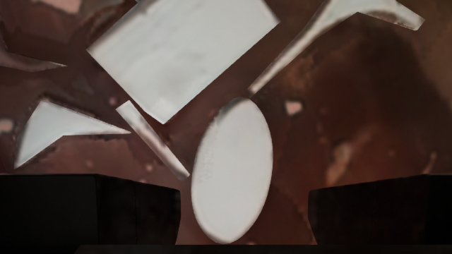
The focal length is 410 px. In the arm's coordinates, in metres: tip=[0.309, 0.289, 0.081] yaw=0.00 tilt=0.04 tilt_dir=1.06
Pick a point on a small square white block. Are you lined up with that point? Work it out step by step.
Small square white block: at (197, 41)
Where the gripper would land: (243, 198)
Error right in the image ≈ -0.017 m
Error up in the image ≈ 0.057 m
Image right, in the arm's axes = (cos(yaw), sin(yaw)) = (cos(0.00), sin(0.00)) = (1.000, 0.000)
Image up, in the arm's axes = (-sin(yaw), cos(yaw)) = (0.000, 1.000)
Move = error right · image right + error up · image up = -0.017 · (1.000, 0.000) + 0.057 · (0.000, 1.000) = (-0.017, 0.057) m
New position = tip + move = (0.309, 0.289) + (-0.017, 0.057) = (0.292, 0.346) m
Length of the move = √((-0.017)² + 0.057²) = 0.059 m
Lined up (within 0.02 m)? 0.059 ≥ 0.02, so no
